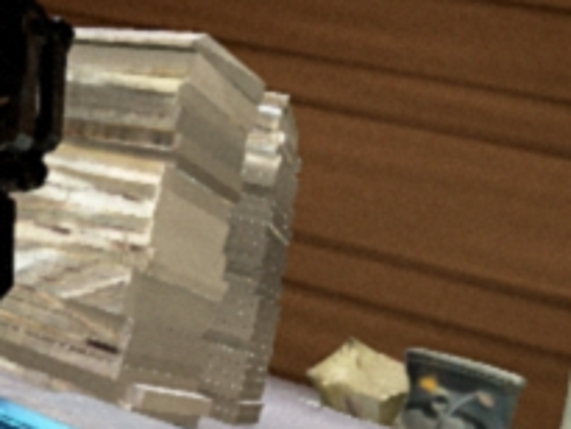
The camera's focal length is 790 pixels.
When you look at this picture and think about how far things are from the camera, which would you say is nearer, point (x=243, y=410) or point (x=79, y=232)? point (x=79, y=232)
Need depth of point (x=235, y=330) from the camera. 30 in
Camera distance of point (x=51, y=263)? 24 in
What's the range from the camera to point (x=182, y=257)? 24 in
Is the gap between the camera and point (x=101, y=215) smaller than 10 in? True or false? false
Give me the direct distance from point (x=73, y=101) to point (x=182, y=257). 6 in
For this image, determine the depth of point (x=73, y=101). 25 in
